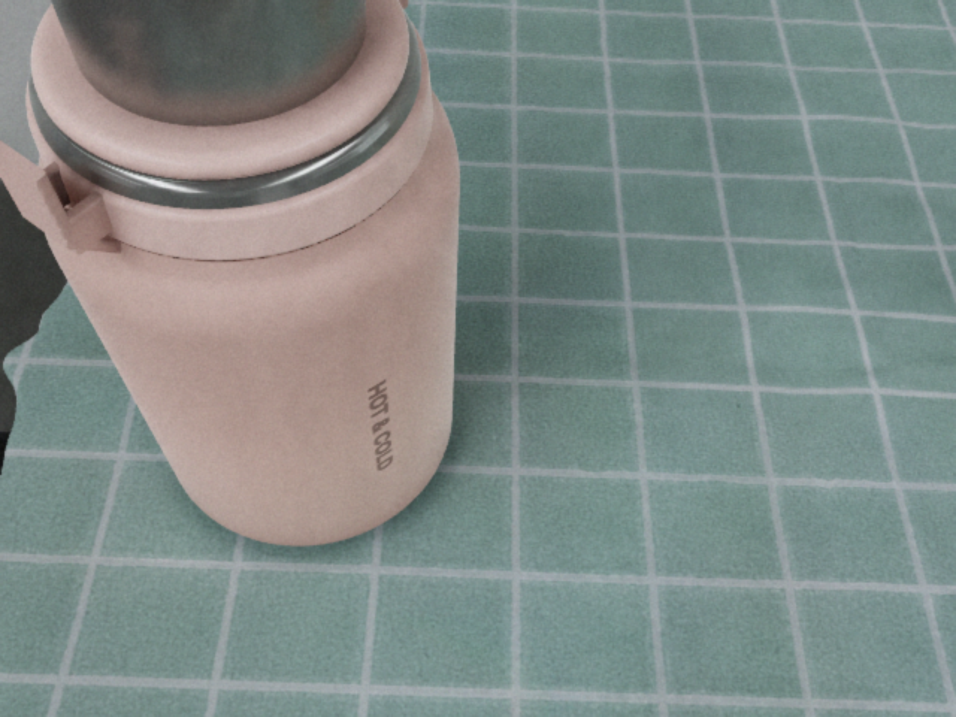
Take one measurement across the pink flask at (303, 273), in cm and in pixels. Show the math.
Actual size ≈ 9.4 cm
Opposite edges: (66, 277), (456, 271)
Size in pixels = √((456 − 66)² + (277 − 271)²) = 390 px
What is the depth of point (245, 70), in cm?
17.0
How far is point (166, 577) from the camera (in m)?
0.307
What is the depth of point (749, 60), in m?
0.465
